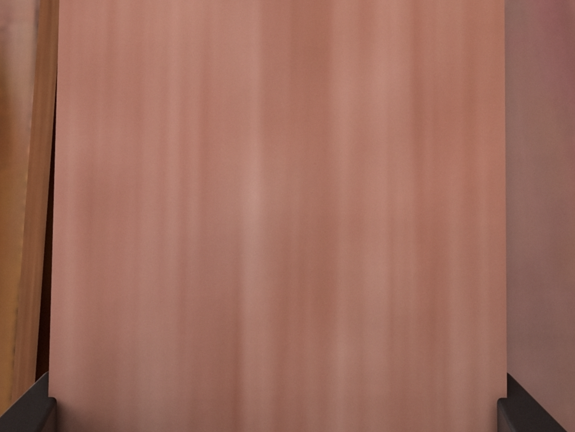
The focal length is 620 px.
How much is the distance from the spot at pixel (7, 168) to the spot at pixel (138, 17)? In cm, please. ~13.6 cm
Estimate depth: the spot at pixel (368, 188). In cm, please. Close to 9.9 cm.
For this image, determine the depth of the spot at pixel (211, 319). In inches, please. 3.8 in or so.
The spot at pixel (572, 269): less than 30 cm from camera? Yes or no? yes
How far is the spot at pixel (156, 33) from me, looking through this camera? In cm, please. 10.0 cm from the camera.
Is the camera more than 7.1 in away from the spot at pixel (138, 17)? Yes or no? no
